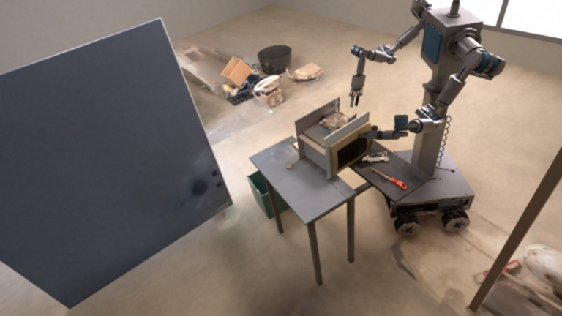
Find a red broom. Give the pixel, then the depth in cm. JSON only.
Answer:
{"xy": [514, 265], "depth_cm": 208.4}

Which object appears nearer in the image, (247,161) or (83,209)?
(83,209)

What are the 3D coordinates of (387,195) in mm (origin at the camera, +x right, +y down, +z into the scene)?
(596, 211, 1762)

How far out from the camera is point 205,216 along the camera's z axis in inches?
110.66

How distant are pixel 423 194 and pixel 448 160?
435mm

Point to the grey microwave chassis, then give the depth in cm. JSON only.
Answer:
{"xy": [333, 152], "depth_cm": 175.9}

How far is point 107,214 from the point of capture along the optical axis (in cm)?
221.8

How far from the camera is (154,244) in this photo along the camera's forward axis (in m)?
2.60

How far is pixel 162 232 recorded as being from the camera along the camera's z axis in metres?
2.59

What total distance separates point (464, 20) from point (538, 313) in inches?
70.53

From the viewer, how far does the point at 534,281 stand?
2054mm

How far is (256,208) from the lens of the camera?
9.386 feet

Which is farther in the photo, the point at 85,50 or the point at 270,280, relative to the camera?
the point at 270,280

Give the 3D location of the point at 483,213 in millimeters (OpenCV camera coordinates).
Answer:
(1593, 435, 2478)

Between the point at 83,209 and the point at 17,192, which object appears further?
the point at 83,209

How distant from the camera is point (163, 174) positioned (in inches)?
92.03

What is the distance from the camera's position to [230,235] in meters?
2.68

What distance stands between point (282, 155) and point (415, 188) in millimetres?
853

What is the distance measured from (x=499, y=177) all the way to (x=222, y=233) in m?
2.43
